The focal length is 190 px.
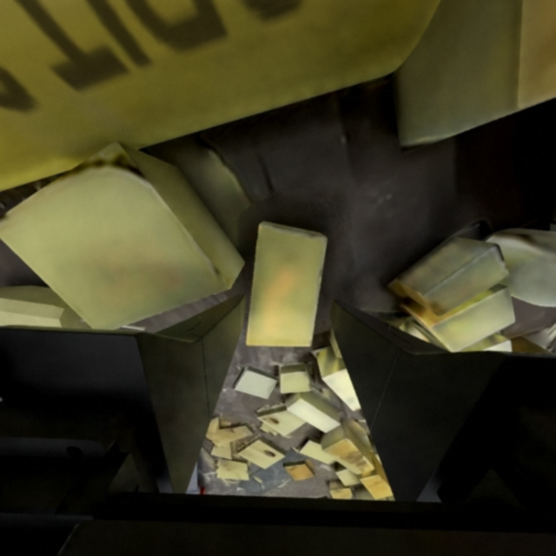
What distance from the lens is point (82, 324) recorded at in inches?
4.36

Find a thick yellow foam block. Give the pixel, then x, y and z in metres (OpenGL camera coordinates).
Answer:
[118,259], at (-0.059, 0.007, -0.071)

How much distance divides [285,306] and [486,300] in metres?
0.095

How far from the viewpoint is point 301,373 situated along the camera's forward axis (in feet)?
0.427

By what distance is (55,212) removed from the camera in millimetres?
65

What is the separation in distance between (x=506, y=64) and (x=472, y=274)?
0.238 feet

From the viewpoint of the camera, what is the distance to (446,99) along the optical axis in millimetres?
62

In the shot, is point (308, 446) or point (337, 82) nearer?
point (337, 82)

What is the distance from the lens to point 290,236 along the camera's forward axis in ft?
0.289

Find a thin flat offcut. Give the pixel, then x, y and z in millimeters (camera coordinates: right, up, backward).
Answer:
(261, 457), at (-15, -160, -170)

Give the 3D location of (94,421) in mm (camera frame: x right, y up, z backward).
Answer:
(-31, -25, -33)

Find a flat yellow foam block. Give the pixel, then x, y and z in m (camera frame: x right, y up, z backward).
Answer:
[294,269], at (0.008, 0.004, -0.094)

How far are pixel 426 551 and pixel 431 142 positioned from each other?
0.105 m

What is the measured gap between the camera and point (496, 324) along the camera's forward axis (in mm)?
94

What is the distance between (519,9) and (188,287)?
4.40 inches

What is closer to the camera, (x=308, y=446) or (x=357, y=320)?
(x=357, y=320)

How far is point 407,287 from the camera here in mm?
104

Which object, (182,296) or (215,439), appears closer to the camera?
(182,296)

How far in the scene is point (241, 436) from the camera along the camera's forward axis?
161 mm

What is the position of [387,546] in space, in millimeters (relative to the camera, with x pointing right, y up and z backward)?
(12, -29, -21)
